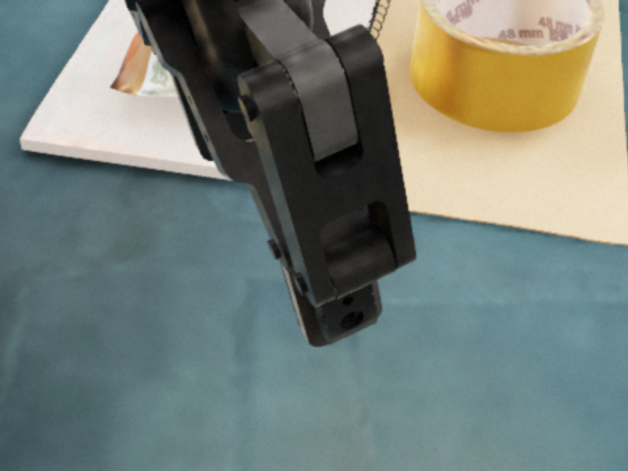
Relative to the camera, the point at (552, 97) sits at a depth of 46 centimeters.
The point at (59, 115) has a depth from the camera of 46 centimeters.
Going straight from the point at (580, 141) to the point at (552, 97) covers 3 centimeters.
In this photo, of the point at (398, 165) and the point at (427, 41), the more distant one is the point at (427, 41).
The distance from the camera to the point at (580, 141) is 47 centimeters.
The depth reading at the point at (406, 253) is 20 centimeters.
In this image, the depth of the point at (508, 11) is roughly 52 centimeters.
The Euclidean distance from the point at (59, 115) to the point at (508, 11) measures 25 centimeters.
